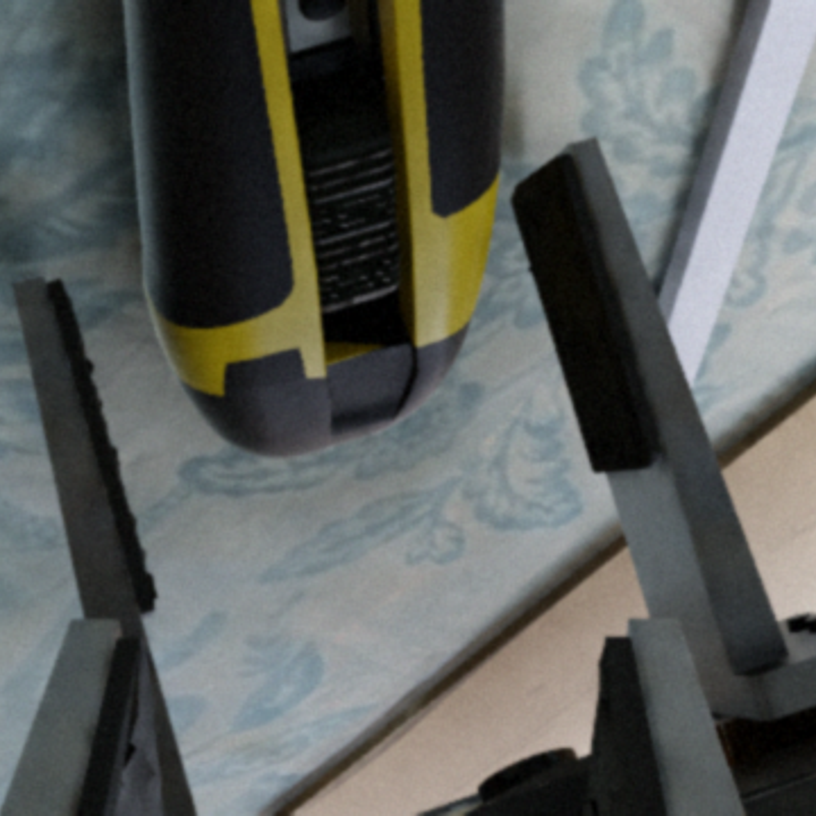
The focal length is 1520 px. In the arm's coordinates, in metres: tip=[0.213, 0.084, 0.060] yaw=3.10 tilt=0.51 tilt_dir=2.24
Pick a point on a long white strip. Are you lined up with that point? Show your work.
Long white strip: at (699, 289)
Going straight down, the gripper lands at: (98, 26)
Gap right in the picture ≈ 0.093 m
Gap up in the picture ≈ -0.080 m
Picture right, in the arm's axes = (cos(yaw), sin(yaw)) = (cos(3.10), sin(3.10)) = (-0.999, 0.042)
Picture up, in the arm's axes = (-sin(yaw), cos(yaw)) = (-0.042, -0.999)
Move = gap right × picture right + gap up × picture up = 0.093 × (-0.999, 0.042) + (-0.080) × (-0.042, -0.999) = (-0.090, 0.084) m
Goal = tip + move = (0.213, 0.084) + (-0.090, 0.084) = (0.123, 0.168) m
Length of the move = √((-0.090)² + 0.084²) = 0.123 m
Lined up (within 0.02 m)? 0.123 ≥ 0.02, so no
